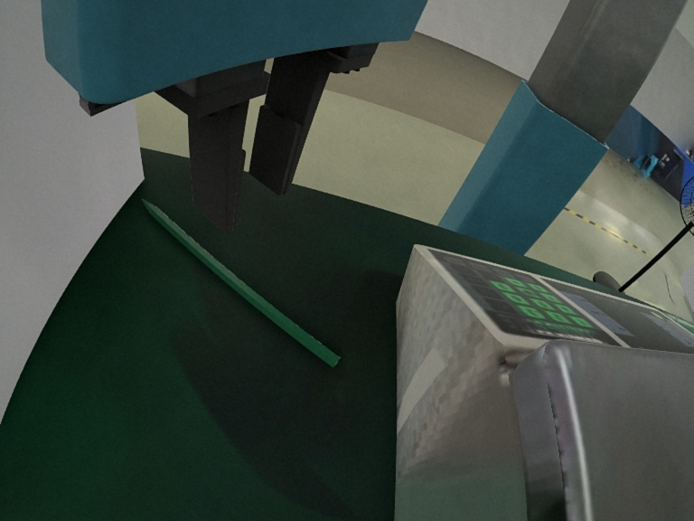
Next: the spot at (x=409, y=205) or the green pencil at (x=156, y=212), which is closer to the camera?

That would be the green pencil at (x=156, y=212).

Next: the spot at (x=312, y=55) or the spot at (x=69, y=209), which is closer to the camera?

That would be the spot at (x=312, y=55).

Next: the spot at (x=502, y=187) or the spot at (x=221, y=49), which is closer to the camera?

That would be the spot at (x=221, y=49).

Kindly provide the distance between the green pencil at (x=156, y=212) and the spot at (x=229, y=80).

Estimated: 15.7 cm.

